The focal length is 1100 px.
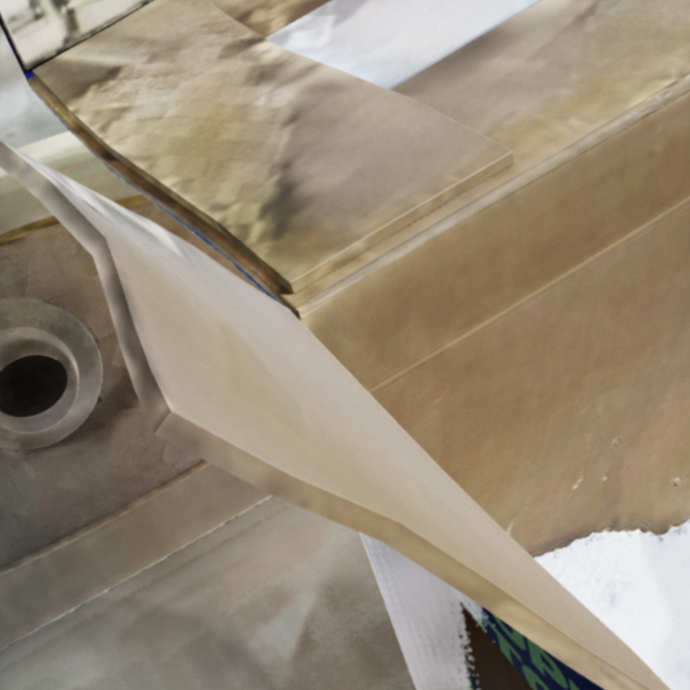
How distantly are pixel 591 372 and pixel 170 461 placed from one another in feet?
0.918

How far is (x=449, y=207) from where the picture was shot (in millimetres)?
218

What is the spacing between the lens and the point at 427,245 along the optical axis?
0.214 meters

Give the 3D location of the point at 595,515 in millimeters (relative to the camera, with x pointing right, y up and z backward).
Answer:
(72, -49, -317)

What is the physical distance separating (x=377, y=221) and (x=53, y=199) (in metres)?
0.082

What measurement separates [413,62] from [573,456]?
0.357ft

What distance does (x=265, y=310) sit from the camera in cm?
18.6

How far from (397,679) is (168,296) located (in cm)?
34.3

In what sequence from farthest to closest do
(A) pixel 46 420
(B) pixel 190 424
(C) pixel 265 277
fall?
(A) pixel 46 420
(C) pixel 265 277
(B) pixel 190 424

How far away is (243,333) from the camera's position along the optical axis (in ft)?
0.509

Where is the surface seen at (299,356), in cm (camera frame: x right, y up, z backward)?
(-0.7, -0.2, -17.1)

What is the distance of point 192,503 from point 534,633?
0.403 metres

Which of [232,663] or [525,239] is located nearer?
[525,239]

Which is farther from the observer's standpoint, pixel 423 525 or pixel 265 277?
pixel 265 277

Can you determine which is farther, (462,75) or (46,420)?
(46,420)

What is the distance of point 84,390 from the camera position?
48.0cm

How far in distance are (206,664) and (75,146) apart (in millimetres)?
234

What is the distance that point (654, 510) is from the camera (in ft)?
1.098

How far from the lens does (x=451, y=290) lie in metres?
0.224

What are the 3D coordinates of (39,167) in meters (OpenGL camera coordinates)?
(-0.044, 0.026, -0.159)

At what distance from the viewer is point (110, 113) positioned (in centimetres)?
29.0

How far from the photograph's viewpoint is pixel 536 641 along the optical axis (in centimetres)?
12.6

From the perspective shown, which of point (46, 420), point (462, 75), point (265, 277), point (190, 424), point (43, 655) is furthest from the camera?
point (43, 655)
